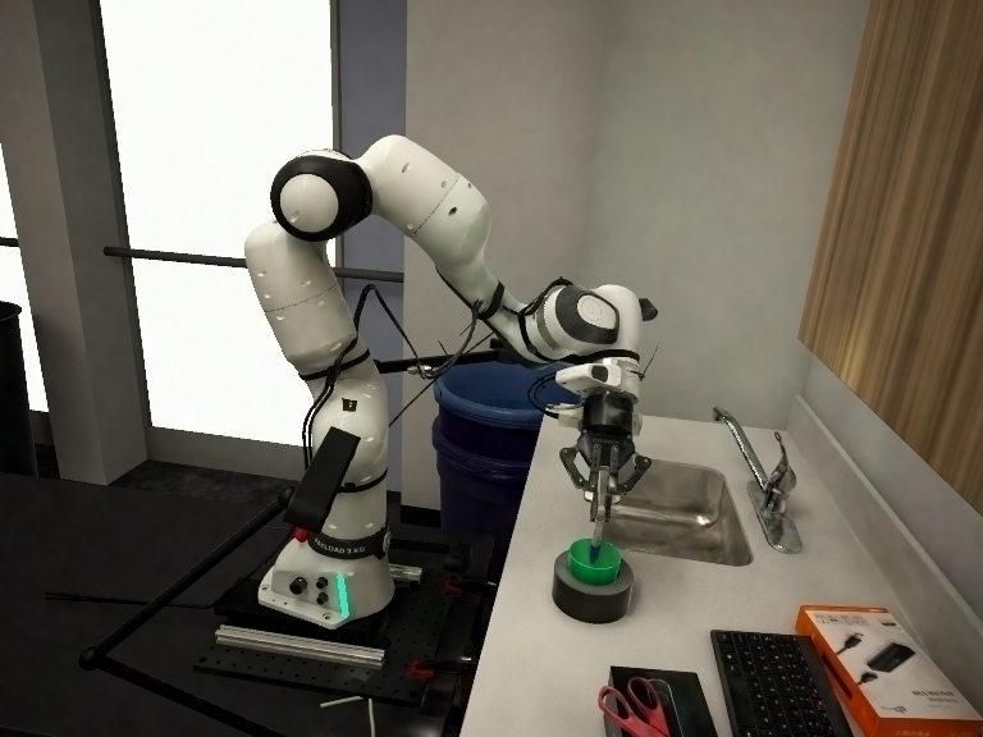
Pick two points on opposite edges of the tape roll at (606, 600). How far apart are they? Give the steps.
Physical size ≈ 11.4 cm
Opposite edges: (553, 581), (630, 595)
Size in the image = √((630 − 553)² + (595 − 581)²) = 78 px
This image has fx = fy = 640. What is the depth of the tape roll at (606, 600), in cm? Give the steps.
Depth = focal length × physical size ÷ size in the image = 640 × 11.4 ÷ 78 = 93.5 cm
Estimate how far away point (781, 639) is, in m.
0.889
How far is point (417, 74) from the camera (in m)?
2.102
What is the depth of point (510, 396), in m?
2.324
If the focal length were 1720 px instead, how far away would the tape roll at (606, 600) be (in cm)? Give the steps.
Depth = focal length × physical size ÷ size in the image = 1720 × 11.4 ÷ 78 = 251.4 cm
